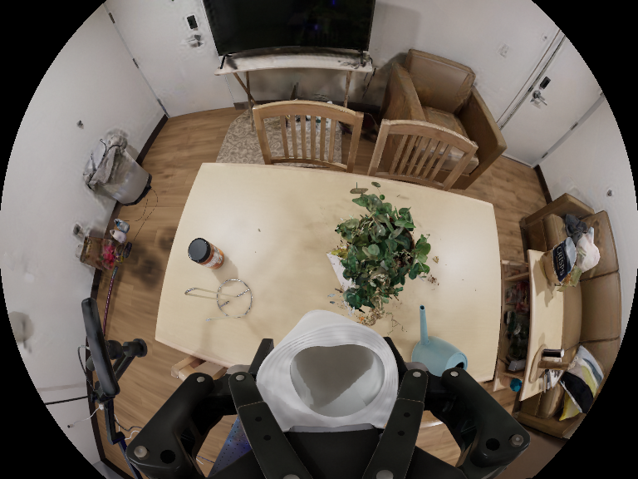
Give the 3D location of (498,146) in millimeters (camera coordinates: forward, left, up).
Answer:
(1033, -1189, 615)

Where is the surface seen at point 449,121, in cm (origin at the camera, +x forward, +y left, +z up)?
(138.4, -105.4, 94.7)

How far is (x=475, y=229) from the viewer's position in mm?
735

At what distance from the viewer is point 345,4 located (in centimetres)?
76.3

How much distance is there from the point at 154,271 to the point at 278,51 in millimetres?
1925

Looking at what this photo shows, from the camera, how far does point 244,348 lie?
0.614 m

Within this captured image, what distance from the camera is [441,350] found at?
485mm

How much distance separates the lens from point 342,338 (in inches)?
3.65

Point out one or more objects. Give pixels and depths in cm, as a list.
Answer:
- green plant (384, 248): 53.4 cm
- jar (216, 264): 65.1 cm
- dining chair (336, 116): 80.9 cm

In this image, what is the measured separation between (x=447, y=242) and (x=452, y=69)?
1.430m

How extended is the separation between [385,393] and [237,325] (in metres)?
0.657

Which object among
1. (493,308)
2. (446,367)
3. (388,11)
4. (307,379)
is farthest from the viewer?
(388,11)

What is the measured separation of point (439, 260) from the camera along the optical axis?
69.8cm

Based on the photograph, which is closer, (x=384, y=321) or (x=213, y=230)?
(x=384, y=321)

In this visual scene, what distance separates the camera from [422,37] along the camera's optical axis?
102.0cm

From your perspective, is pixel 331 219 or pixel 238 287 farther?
pixel 331 219

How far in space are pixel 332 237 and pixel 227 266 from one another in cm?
36.8

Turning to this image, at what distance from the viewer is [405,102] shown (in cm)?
108.8
